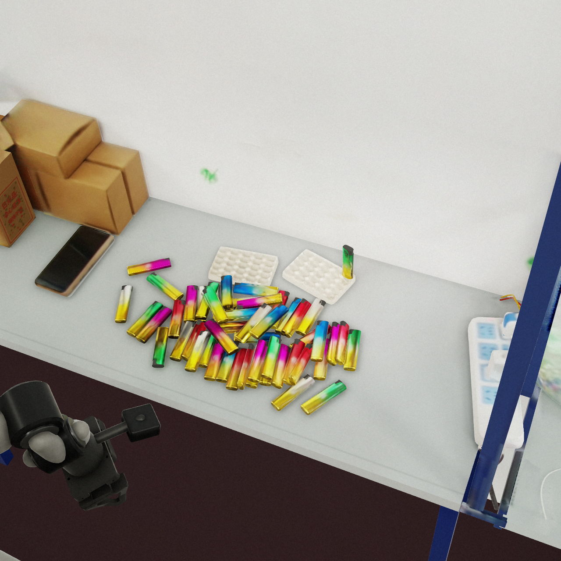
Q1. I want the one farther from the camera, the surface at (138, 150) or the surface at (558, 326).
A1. I'd go with the surface at (138, 150).

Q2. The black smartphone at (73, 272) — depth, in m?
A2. The camera is 1.53 meters from the black smartphone at (73, 272).

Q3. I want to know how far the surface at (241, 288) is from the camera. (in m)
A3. Around 1.48 meters.

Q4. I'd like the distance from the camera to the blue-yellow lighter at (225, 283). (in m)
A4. About 1.48 meters from the camera.

